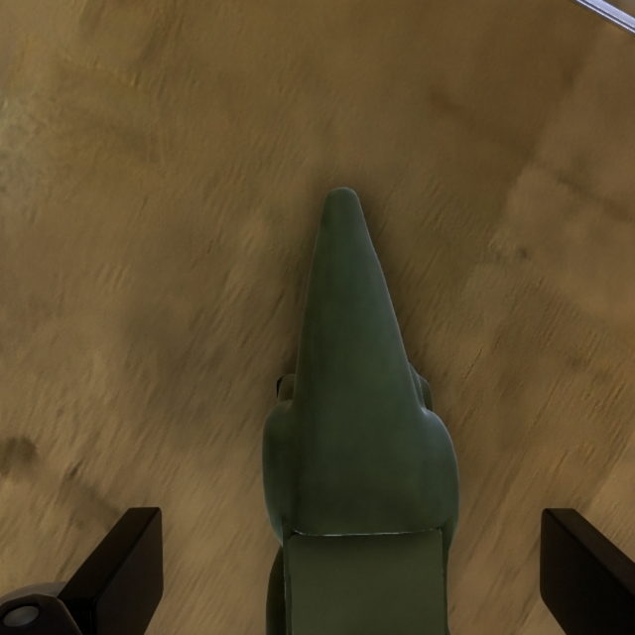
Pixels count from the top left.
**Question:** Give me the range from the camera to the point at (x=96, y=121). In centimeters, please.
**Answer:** 14.7

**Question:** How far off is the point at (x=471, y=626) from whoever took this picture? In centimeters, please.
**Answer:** 15.9

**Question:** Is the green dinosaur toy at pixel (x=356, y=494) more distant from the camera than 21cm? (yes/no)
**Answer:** No.

